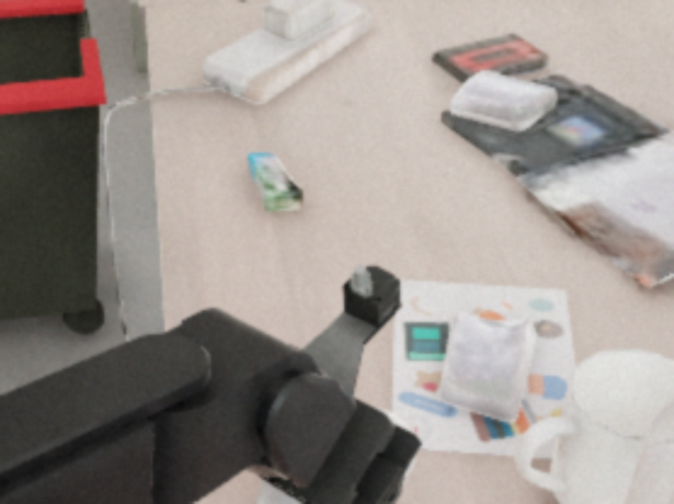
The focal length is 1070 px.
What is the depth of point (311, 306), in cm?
94.9
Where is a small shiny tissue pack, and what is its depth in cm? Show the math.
Position in the image: (493, 381)
Opposite edges: (446, 354), (528, 372)
Span in the image = √((528 − 446)² + (372 − 354)²) = 84 px
Physical span ≈ 6.7 cm
Depth = focal length × physical span ÷ span in the image = 1070 × 6.7 ÷ 84 = 85.3 cm
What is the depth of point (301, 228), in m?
1.039
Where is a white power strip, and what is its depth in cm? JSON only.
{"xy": [250, 81], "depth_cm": 121.0}
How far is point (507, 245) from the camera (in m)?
1.010
